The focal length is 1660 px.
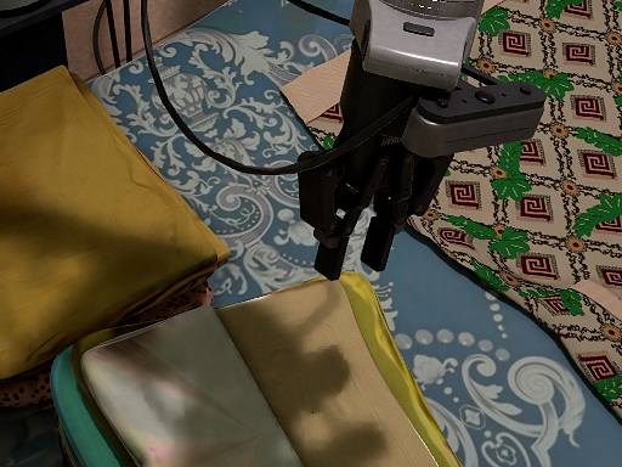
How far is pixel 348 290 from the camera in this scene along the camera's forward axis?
143.8cm

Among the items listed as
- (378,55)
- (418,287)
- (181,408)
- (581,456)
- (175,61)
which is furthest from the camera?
(175,61)

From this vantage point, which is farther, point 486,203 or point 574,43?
point 574,43

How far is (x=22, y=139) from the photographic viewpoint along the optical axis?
5.249 feet

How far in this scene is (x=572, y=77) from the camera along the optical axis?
67.76 inches

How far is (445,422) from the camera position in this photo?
4.888 feet

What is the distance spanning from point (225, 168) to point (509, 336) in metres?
0.328

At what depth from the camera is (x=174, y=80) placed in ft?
5.575

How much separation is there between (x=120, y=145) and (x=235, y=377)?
35.5 centimetres

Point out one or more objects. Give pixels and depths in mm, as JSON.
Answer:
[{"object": "turquoise folded shirt", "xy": [75, 414], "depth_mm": 1326}, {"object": "white folded shirt", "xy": [181, 405], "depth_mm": 1318}, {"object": "stool", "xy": [101, 10], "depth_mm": 2325}]

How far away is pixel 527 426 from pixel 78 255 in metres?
0.435

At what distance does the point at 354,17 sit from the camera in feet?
3.788

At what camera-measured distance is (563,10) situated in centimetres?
177.5

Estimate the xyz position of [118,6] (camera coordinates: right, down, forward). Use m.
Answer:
(-0.271, -0.319, 2.342)

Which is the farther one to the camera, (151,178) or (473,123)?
(151,178)

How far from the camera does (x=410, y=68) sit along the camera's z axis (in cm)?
108.9

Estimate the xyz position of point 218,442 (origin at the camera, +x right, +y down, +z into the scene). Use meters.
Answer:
(-0.073, 0.163, 1.303)

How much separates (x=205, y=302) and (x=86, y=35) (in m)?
0.867
